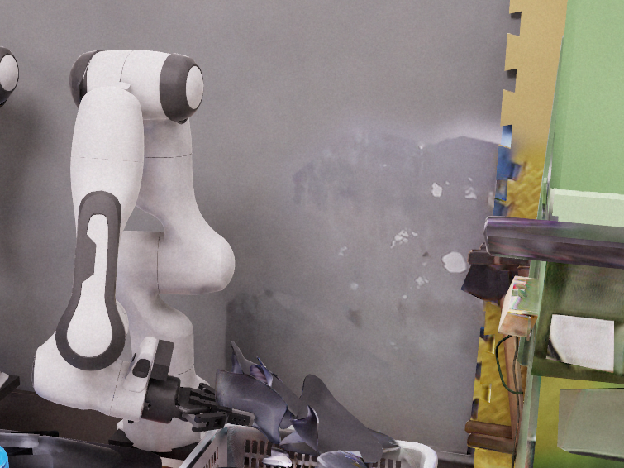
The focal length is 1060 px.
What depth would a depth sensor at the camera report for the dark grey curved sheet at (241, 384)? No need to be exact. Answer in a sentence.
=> The picture puts the dark grey curved sheet at (241, 384) at a depth of 5 feet.
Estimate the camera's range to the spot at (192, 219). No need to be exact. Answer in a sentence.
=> From the viewpoint of this photo, the spot at (192, 219) is 6 feet away.
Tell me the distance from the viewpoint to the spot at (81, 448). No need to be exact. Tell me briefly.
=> The depth at the spot at (81, 448) is 6 feet.
